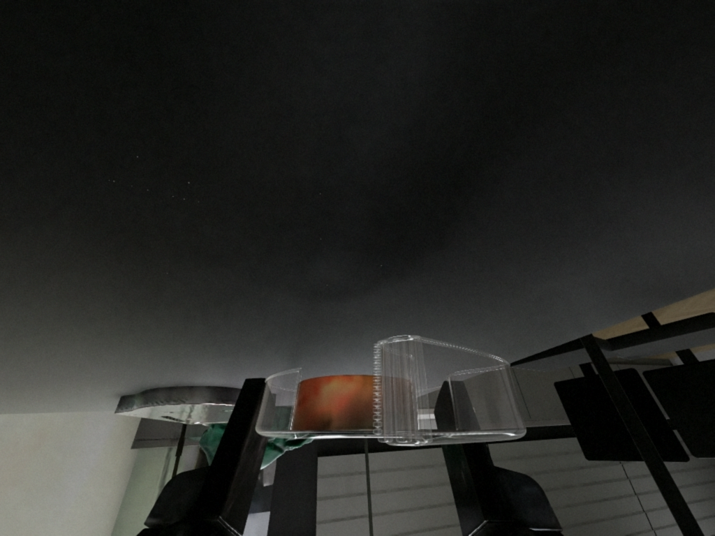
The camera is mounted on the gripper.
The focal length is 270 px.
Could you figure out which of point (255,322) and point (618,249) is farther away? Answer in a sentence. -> Between point (255,322) and point (618,249), the object deeper in the scene is point (255,322).
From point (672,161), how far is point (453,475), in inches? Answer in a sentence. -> The distance of point (672,161) from point (453,475) is about 4.6 inches.
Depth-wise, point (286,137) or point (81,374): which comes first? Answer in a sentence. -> Between point (286,137) and point (81,374), the one that comes first in depth is point (286,137).
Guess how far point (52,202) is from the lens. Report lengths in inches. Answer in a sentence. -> Along the camera's viewing axis, point (52,202) is 3.1 inches out.
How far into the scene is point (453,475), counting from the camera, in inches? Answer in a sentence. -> Point (453,475) is at a depth of 3.3 inches.
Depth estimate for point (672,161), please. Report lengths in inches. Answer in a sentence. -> In this image, the depth of point (672,161) is roughly 3.1 inches.
